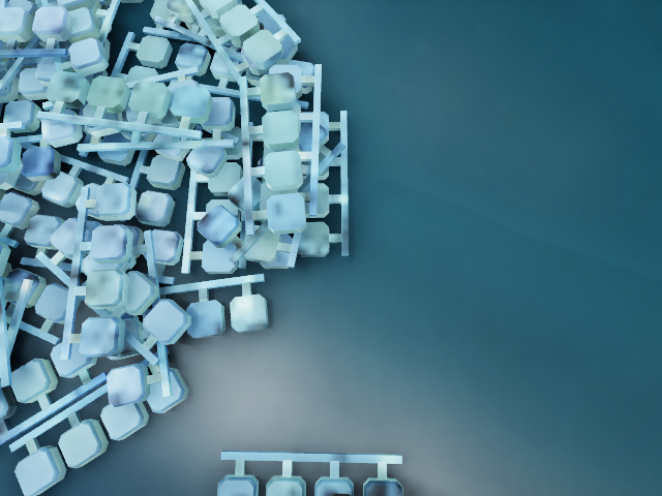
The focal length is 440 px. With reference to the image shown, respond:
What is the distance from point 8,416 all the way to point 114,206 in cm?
7.0

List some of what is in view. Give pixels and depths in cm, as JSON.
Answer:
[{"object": "button strip", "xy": [293, 487], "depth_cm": 12.0}]

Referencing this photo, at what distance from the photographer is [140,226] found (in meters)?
0.147

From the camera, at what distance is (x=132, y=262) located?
13.7cm

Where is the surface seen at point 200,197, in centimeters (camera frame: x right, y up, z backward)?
(-4.4, 1.7, -14.9)

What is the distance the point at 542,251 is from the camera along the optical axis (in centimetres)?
14.0

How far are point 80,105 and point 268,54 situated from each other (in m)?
0.061

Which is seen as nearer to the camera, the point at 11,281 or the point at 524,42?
the point at 11,281

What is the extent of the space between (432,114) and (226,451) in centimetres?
12.7

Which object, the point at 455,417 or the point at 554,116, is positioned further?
the point at 554,116

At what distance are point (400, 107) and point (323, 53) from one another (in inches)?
1.43

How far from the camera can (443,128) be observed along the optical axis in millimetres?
153

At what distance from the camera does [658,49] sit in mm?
159

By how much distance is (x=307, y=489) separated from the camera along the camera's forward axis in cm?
12.4

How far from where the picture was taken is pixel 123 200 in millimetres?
130

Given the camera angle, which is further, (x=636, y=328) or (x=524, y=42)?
(x=524, y=42)

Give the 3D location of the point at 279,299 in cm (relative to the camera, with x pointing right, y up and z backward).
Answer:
(-1.6, -1.6, -13.9)

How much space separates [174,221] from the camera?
0.147 meters
